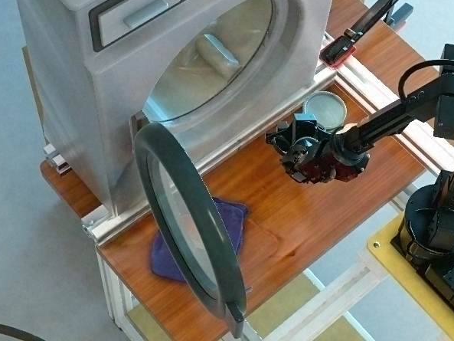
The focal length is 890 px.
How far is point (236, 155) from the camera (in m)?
1.350
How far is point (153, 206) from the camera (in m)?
1.130
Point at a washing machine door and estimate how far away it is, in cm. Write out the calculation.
Pixel: (157, 148)
Opposite edges: (142, 127), (242, 328)
Size in pixels = sqrt((242 - 142)**2 + (328 - 127)**2) = 225 px
Physical size ~ 24.7 cm
Depth = focal length * physical size / size in pixels = 890 * 24.7 / 225 = 97.7 cm
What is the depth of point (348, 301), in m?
1.207
